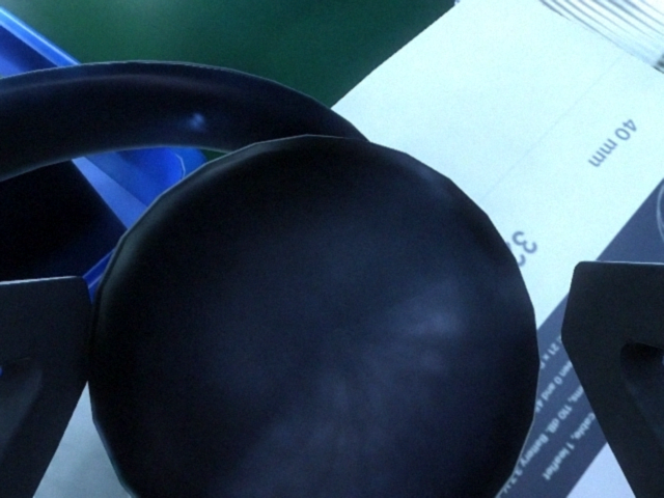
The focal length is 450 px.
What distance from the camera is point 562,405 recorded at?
15.0cm

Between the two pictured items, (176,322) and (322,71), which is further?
(322,71)

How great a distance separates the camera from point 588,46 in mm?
205

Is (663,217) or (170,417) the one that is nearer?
(170,417)

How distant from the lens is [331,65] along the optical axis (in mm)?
322

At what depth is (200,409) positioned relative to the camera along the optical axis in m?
0.064

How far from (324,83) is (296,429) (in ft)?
0.940

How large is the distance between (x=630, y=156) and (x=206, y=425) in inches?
7.61

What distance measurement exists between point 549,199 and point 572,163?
0.020 meters

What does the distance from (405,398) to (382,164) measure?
4.0 centimetres

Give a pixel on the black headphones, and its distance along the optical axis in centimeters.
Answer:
(365, 305), 7.2 centimeters

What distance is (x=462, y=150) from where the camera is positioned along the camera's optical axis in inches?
7.32

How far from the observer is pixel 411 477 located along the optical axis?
0.067 metres

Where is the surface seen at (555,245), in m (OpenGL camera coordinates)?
(0.084, 0.001, -0.170)

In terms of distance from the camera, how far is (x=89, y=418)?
0.499ft

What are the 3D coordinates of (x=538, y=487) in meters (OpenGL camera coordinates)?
(0.065, -0.074, -0.141)

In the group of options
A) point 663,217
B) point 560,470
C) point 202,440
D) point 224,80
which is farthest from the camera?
point 663,217

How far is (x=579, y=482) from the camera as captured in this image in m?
0.141
